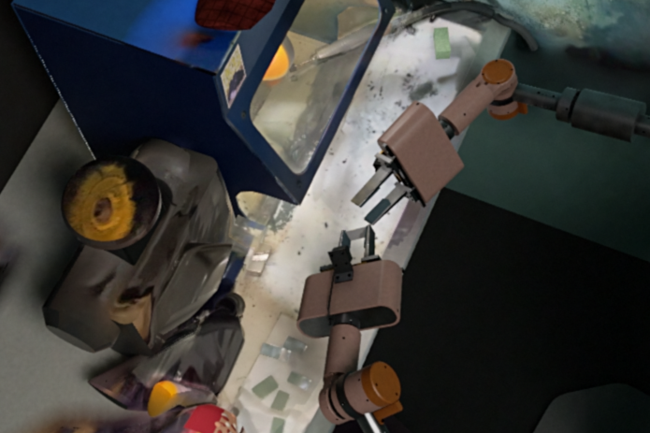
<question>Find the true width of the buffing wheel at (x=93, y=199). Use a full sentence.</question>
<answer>The width across the buffing wheel at (x=93, y=199) works out to 0.14 meters.</answer>
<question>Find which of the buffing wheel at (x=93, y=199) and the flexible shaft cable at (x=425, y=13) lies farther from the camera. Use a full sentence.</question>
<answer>Of the buffing wheel at (x=93, y=199) and the flexible shaft cable at (x=425, y=13), the one with the larger depth is the flexible shaft cable.</answer>
